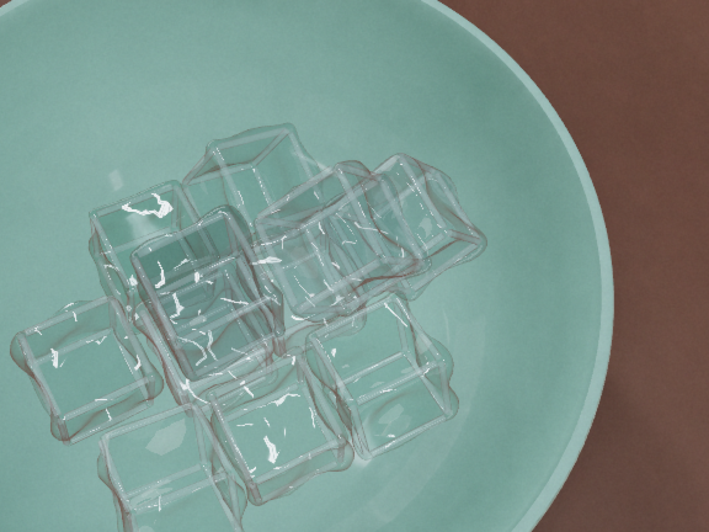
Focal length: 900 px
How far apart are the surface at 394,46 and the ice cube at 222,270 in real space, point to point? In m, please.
0.062m.

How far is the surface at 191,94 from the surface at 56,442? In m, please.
0.082m.

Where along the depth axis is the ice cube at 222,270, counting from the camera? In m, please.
0.161m.

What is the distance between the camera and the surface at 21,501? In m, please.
0.173m.

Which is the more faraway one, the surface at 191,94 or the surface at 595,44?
The surface at 595,44.

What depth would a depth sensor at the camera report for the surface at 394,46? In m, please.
0.188m.

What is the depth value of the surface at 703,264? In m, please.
0.222m.

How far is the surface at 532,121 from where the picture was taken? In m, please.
0.170m.

